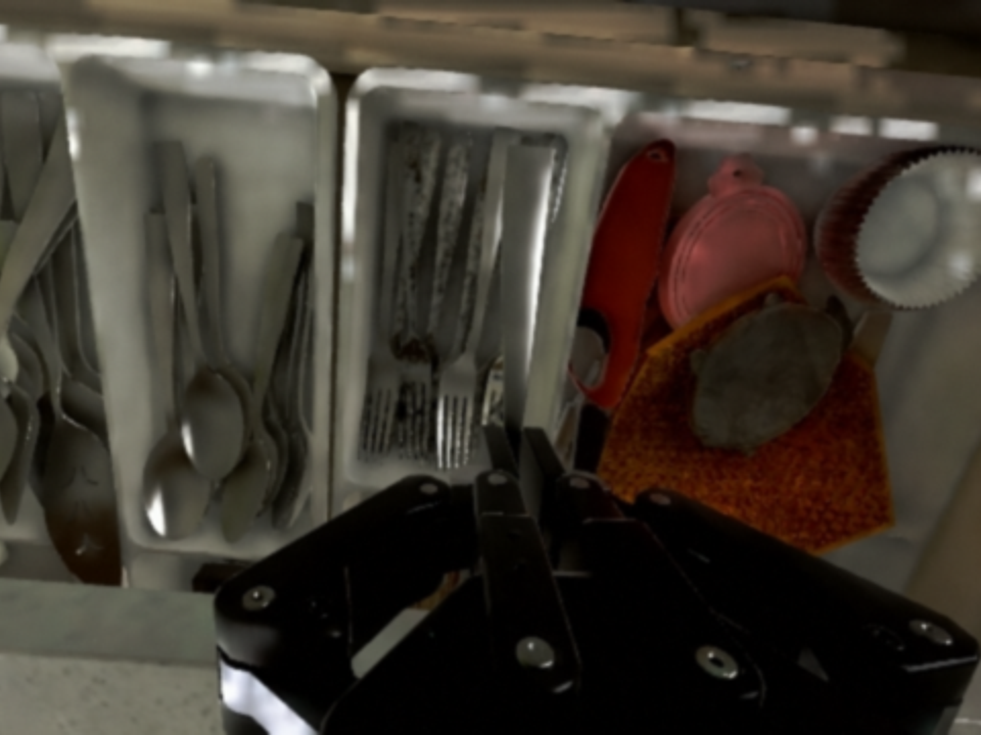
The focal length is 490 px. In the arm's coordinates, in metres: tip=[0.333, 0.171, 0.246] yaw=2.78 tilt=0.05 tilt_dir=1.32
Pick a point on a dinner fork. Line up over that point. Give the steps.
Dinner fork: pixel (458, 378)
Going straight down, the gripper lands at: (475, 340)
Offset right in the picture ~ -0.010 m
Offset up in the picture ~ -0.022 m
Picture right, in the arm's axes = (cos(yaw), sin(yaw)) = (cos(2.78), sin(2.78)) = (-0.935, 0.354)
Picture up, in the arm's axes = (-sin(yaw), cos(yaw)) = (-0.354, -0.935)
Move = offset right * picture right + offset up * picture up = -0.010 * (-0.935, 0.354) + (-0.022) * (-0.354, -0.935) = (0.017, 0.017) m
Target = tip + move = (0.333, 0.171) + (0.017, 0.017) = (0.350, 0.188) m
Length of the move = sqrt(0.017**2 + 0.017**2) = 0.024 m
Lined up to begin with (within 0.02 m)? 0.024 >= 0.02, so no
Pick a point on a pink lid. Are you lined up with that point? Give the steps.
Pink lid: pixel (718, 235)
Going straight down, the gripper lands at: (475, 340)
Offset right in the picture ~ 0.124 m
Offset up in the picture ~ 0.073 m
Picture right, in the arm's axes = (cos(yaw), sin(yaw)) = (cos(2.78), sin(2.78)) = (-0.935, 0.354)
Picture up, in the arm's axes = (-sin(yaw), cos(yaw)) = (-0.354, -0.935)
Move = offset right * picture right + offset up * picture up = 0.124 * (-0.935, 0.354) + 0.073 * (-0.354, -0.935) = (-0.142, -0.024) m
Target = tip + move = (0.333, 0.171) + (-0.142, -0.024) = (0.191, 0.147) m
Length of the move = sqrt((-0.142)**2 + (-0.024)**2) = 0.144 m
Lined up (within 0.02 m)? 0.144 >= 0.02, so no
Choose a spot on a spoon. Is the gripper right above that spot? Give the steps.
Spoon: pixel (244, 476)
Going straight down, the gripper lands at: (475, 340)
Offset right in the picture ~ -0.145 m
Offset up in the picture ~ -0.097 m
Picture right, in the arm's axes = (cos(yaw), sin(yaw)) = (cos(2.78), sin(2.78)) = (-0.935, 0.354)
Picture up, in the arm's axes = (-sin(yaw), cos(yaw)) = (-0.354, -0.935)
Move = offset right * picture right + offset up * picture up = -0.145 * (-0.935, 0.354) + (-0.097) * (-0.354, -0.935) = (0.170, 0.039) m
Target = tip + move = (0.333, 0.171) + (0.170, 0.039) = (0.503, 0.210) m
Length of the move = sqrt(0.170**2 + 0.039**2) = 0.174 m
Lined up (within 0.02 m)? 0.174 >= 0.02, so no
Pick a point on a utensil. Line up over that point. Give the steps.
Utensil: pixel (21, 141)
Going straight down, the gripper lands at: (475, 340)
Offset right in the picture ~ -0.258 m
Offset up in the picture ~ 0.099 m
Picture right, in the arm's axes = (cos(yaw), sin(yaw)) = (cos(2.78), sin(2.78)) = (-0.935, 0.354)
Picture up, in the arm's axes = (-sin(yaw), cos(yaw)) = (-0.354, -0.935)
Move = offset right * picture right + offset up * picture up = -0.258 * (-0.935, 0.354) + 0.099 * (-0.354, -0.935) = (0.206, -0.184) m
Target = tip + move = (0.333, 0.171) + (0.206, -0.184) = (0.539, -0.013) m
Length of the move = sqrt(0.206**2 + (-0.184)**2) = 0.276 m
Lined up to begin with (within 0.02 m)? 0.276 >= 0.02, so no
